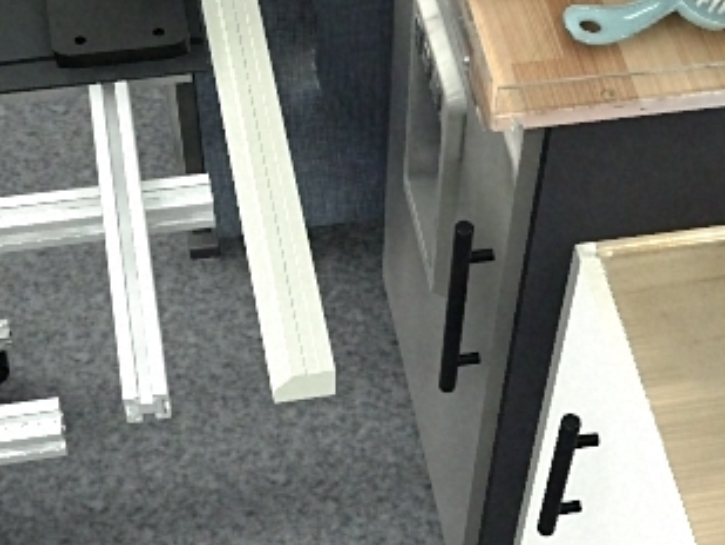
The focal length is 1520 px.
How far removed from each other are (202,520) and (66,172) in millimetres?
430

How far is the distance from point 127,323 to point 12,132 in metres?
0.943

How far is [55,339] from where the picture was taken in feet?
4.706

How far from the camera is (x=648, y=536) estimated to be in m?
0.809

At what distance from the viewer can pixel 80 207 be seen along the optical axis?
30.32 inches

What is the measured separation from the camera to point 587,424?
90.9cm

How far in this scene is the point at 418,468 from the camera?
1.353 metres

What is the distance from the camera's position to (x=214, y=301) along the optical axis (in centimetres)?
146.5

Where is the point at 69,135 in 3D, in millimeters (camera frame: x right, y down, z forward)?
(-301, -140, 1594)

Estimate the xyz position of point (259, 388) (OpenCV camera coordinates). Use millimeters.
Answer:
(-95, 107, 1403)

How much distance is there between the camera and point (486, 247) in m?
0.948

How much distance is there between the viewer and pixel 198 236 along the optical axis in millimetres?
1491

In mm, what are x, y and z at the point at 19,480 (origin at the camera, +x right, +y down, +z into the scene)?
(-301, 183, 1340)

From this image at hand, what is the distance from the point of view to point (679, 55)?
32.30 inches

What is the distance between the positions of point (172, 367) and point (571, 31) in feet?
2.295

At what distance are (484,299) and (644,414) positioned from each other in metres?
0.185
